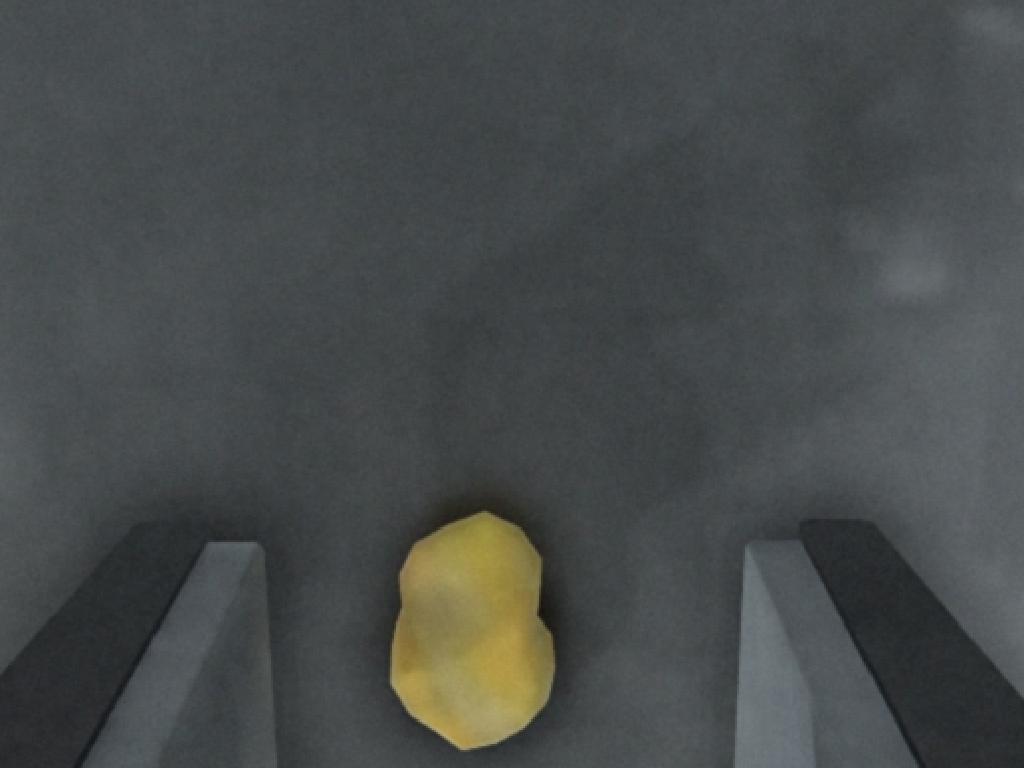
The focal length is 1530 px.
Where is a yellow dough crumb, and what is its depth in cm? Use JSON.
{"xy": [477, 653], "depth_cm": 9.7}
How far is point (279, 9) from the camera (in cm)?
9.0
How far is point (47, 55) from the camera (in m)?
0.091
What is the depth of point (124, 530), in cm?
10.1
